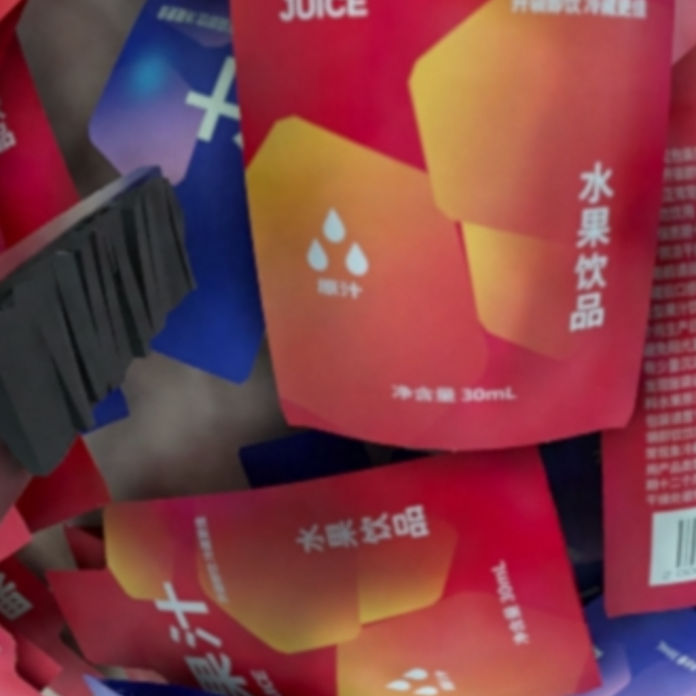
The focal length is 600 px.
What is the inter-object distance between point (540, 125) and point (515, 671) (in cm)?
10.5

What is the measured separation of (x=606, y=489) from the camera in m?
0.11

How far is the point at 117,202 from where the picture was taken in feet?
0.24

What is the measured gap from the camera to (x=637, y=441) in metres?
0.10

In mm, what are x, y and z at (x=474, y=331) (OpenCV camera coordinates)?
(19, -2, 89)

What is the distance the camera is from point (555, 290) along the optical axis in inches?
3.35

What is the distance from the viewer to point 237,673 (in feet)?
0.42

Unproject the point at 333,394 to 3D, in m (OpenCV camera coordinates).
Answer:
(-0.003, 0.008, 0.105)

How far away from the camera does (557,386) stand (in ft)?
0.31

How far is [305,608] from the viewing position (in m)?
0.12

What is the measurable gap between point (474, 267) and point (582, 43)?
35 millimetres

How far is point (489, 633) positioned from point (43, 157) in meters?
0.13

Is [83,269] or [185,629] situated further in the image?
[185,629]

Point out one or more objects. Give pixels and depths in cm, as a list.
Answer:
- red pouch (485, 34): 6.8 cm

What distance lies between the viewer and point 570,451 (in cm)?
12.0

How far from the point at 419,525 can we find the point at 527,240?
0.06 meters

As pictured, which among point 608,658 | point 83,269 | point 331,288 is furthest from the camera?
point 608,658

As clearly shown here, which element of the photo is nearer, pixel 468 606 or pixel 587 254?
pixel 587 254
